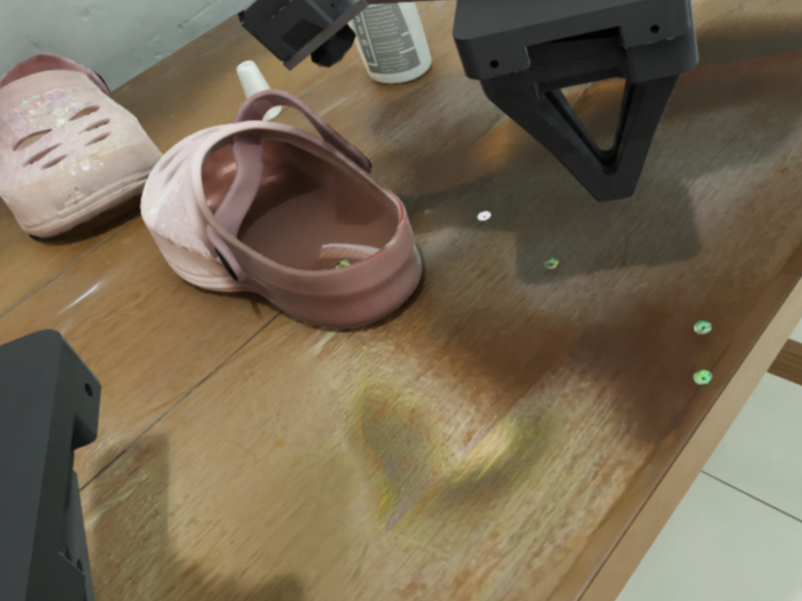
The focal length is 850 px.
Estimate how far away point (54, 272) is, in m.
0.415
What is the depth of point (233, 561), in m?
0.269
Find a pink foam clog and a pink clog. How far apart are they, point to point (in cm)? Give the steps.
Pink foam clog: pixel (224, 180), depth: about 41.6 cm
Pink clog: pixel (19, 133), depth: about 42.7 cm
Difference in the image plane: about 11.0 cm
Depth difference = 42.7 - 41.6 = 1.1 cm
Distance = sqrt(difference in the image plane^2 + depth difference^2) = sqrt(11.0^2 + 1.1^2) = 11.1 cm
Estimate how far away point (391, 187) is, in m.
0.404
